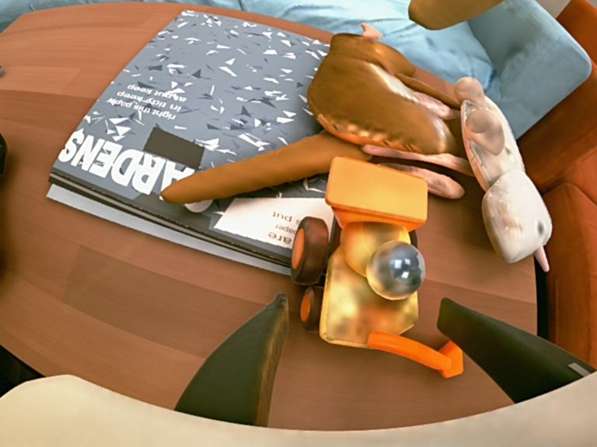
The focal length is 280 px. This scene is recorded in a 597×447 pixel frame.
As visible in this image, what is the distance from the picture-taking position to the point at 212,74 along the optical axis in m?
0.235

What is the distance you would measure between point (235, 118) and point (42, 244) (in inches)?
7.37

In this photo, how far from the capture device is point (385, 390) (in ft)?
0.546

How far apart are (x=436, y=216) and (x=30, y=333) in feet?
1.126

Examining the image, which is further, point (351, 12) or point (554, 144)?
point (554, 144)

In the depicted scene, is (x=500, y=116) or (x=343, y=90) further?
(x=500, y=116)

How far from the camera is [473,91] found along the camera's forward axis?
8.67 inches

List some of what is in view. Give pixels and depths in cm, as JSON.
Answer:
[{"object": "white plush toy", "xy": [508, 231], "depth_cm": 16.3}, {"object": "orange toy excavator", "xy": [360, 195], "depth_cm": 12.4}]

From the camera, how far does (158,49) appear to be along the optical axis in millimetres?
237

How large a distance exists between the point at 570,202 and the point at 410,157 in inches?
23.90

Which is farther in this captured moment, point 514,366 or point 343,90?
point 343,90

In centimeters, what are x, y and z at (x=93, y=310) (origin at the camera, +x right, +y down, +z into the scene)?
(-13.5, 5.8, 14.5)

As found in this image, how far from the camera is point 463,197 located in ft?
0.821

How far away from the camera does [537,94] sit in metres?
0.460

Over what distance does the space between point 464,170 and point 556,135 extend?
632mm

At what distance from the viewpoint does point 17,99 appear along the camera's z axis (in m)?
0.184

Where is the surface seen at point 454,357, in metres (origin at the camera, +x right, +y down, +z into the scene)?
(0.112, 0.096, 0.164)

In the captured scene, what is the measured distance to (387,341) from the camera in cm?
13.3
